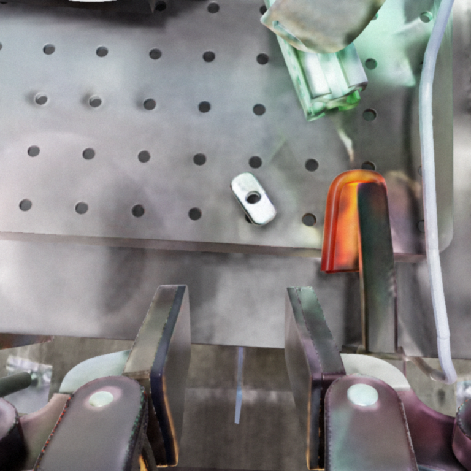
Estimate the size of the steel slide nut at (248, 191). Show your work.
Real span: about 2.5 cm
Edges: (237, 175), (268, 221)
Span in pixels = sqrt((268 - 237)^2 + (221 - 175)^2) = 55 px
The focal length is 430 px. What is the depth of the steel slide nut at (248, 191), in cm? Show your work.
Distance from the camera = focal length * real span / span in pixels = 430 * 2.5 / 55 = 19.5 cm
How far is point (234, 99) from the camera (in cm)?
20.2
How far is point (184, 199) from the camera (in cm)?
19.5
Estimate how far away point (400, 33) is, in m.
0.207
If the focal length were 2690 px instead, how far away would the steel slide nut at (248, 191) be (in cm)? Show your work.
Distance from the camera = focal length * real span / span in pixels = 2690 * 2.5 / 55 = 122.3 cm
